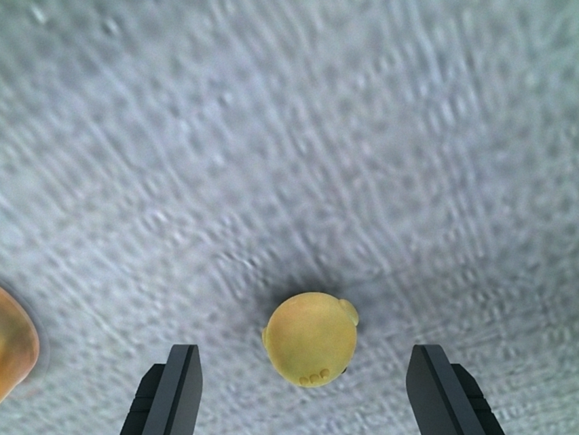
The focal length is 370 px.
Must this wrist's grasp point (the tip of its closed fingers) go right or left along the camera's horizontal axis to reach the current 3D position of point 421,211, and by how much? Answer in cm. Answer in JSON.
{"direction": "right", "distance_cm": 4.4}

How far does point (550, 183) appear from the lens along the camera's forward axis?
132mm

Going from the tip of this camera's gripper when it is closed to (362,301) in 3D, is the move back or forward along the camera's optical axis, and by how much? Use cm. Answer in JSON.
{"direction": "forward", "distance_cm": 3.8}

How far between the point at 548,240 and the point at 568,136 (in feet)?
0.134

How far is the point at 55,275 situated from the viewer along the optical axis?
14.8 cm

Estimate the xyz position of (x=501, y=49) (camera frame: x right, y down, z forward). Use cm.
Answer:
(6.4, -5.0, 11.2)

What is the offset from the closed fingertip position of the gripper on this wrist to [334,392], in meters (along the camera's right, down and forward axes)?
(0.017, 0.040, 0.064)

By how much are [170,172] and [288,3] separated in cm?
6.6

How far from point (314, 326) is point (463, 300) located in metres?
0.071

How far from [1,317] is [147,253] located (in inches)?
2.53

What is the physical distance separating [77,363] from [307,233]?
128 mm

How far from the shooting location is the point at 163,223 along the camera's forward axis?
13.8 cm

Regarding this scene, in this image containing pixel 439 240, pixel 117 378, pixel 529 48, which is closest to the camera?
pixel 529 48

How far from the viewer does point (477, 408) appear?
97 millimetres

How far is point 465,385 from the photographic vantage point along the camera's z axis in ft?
0.338

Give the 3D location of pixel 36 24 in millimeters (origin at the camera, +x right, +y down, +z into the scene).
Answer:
(-74, -57, 106)

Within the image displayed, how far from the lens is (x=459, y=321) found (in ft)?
0.527

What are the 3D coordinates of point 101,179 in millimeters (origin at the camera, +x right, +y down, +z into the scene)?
(-67, -14, 129)

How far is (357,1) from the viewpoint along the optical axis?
0.344ft

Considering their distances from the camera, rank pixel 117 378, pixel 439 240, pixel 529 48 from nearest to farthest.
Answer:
pixel 529 48
pixel 439 240
pixel 117 378

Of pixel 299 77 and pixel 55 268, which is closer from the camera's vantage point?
pixel 299 77

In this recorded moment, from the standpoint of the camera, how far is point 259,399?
0.603ft

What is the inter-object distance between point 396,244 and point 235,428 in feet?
0.438

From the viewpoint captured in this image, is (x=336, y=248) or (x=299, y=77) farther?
(x=336, y=248)

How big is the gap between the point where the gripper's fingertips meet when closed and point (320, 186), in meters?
0.059

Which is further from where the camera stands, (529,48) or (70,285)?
(70,285)

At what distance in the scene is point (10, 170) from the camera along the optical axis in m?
0.127
